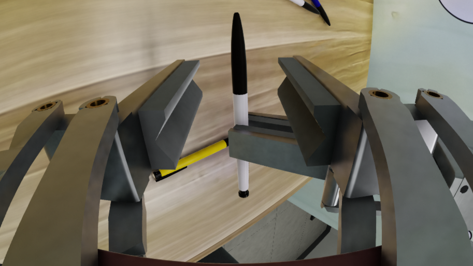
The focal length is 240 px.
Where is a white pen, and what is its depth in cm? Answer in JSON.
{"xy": [240, 58], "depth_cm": 14.4}
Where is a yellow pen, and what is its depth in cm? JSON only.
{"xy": [157, 176], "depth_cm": 22.8}
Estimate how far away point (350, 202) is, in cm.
5.4
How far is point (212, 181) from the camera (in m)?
0.293
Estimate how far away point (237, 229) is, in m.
0.365
